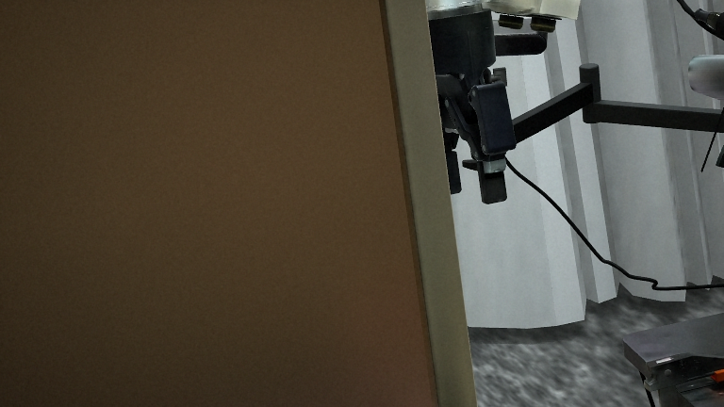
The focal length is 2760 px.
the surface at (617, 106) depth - 11 ft
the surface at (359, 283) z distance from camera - 4 ft
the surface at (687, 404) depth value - 9 ft
